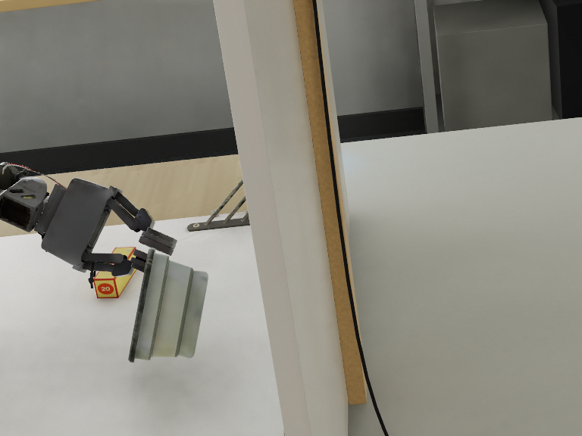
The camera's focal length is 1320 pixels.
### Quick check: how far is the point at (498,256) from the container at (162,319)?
around 1.6 feet

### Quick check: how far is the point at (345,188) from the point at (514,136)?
around 1.1 feet

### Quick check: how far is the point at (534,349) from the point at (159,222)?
around 1.9 feet

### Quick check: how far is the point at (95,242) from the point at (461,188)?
around 1.9 feet

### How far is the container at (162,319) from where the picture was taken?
around 4.1 feet

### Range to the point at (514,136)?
around 6.1 feet

